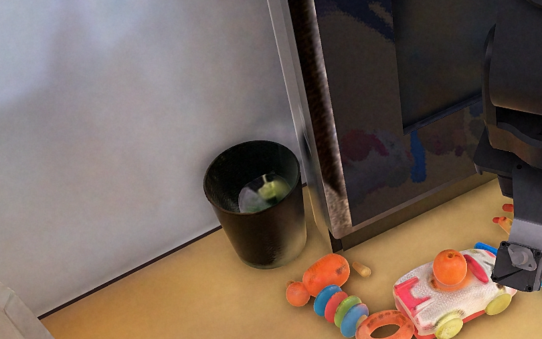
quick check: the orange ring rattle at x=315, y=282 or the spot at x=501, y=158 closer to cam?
the spot at x=501, y=158

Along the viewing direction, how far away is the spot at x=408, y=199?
76.7 cm

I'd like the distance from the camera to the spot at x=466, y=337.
72.2 cm

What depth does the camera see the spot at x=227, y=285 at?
79.8 cm

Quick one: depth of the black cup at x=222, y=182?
79.4 cm

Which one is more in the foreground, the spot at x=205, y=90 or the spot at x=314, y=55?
the spot at x=314, y=55

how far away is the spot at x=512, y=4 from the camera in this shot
47.9 cm

